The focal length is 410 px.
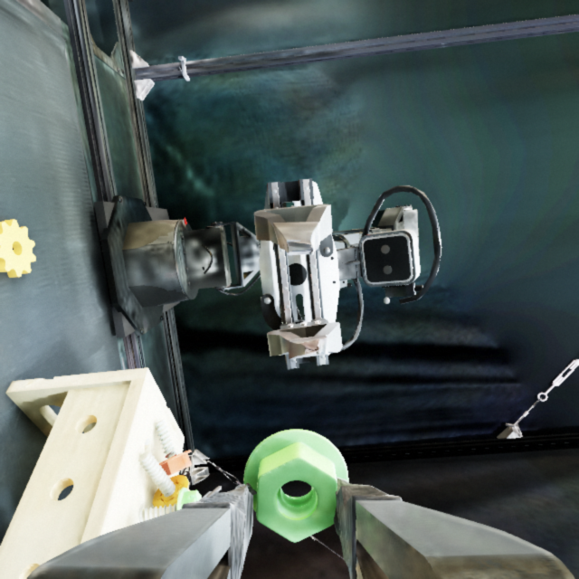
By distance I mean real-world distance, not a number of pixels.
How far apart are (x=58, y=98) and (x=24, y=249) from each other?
218 mm

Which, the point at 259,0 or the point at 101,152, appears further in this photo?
the point at 259,0

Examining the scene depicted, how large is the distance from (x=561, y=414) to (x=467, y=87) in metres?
0.646

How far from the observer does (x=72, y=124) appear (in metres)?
0.526

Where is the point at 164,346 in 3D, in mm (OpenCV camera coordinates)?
(-237, 107, 779)

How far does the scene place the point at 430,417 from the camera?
816 mm

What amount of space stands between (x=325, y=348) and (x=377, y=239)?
14.2 centimetres

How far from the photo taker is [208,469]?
0.825m

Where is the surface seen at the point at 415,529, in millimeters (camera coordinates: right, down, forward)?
(23, 44, 76)

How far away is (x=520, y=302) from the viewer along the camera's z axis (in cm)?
77.6

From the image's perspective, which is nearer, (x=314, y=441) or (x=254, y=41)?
(x=314, y=441)

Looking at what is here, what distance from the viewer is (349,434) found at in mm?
828

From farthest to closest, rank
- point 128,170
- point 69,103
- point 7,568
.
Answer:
point 128,170 → point 69,103 → point 7,568

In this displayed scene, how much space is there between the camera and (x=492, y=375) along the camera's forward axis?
31.11 inches

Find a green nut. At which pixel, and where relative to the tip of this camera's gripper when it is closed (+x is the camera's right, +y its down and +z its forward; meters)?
[270, 510], offset (-0.007, 0.002, -0.008)

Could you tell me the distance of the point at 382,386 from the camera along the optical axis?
2.626ft

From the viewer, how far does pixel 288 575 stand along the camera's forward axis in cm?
57.5

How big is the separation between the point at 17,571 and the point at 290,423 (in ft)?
1.951
